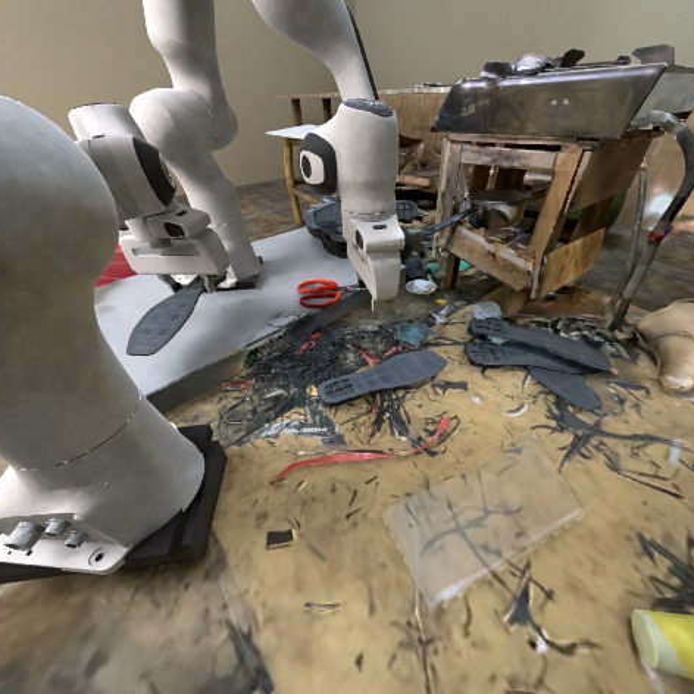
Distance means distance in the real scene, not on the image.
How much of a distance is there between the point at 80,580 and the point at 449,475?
0.491 metres

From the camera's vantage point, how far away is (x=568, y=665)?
0.287 m

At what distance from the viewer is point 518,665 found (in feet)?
0.952

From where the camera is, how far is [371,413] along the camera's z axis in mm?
545

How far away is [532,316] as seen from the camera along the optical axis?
0.737m

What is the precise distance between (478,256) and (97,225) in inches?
28.98

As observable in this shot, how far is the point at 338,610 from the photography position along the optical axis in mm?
334

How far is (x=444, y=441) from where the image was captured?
491 mm

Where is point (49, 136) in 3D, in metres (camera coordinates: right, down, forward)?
(-0.154, -0.110, 0.168)

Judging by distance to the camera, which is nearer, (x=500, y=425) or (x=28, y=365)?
(x=28, y=365)

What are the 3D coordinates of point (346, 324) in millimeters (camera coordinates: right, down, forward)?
(2, -58, 778)

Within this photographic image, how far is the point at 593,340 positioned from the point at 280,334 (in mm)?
695

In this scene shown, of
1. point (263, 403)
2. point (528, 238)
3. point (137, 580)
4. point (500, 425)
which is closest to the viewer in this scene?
point (137, 580)

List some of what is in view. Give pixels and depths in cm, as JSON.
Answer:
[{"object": "grey rubber sole", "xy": [431, 360], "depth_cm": 64.3}, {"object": "clear plastic sheet", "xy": [519, 485], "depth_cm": 42.5}]

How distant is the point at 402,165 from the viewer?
1.355 metres

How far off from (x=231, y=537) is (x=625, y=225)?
1.745 m

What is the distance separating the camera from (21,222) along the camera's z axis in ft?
0.509

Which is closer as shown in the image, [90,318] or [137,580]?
[90,318]
